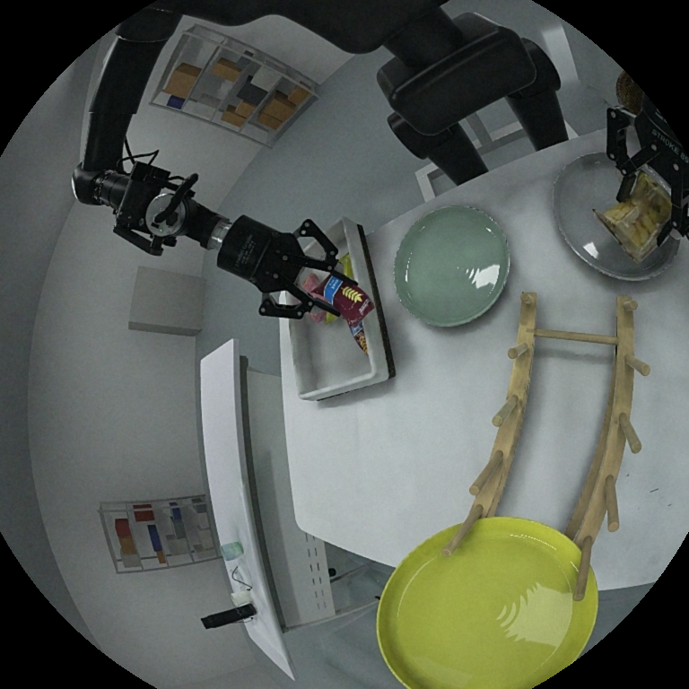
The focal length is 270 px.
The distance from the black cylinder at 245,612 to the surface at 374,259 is 1.339 m.
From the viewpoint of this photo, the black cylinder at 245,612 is 0.657 m away.
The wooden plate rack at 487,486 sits 0.210 m from the camera.
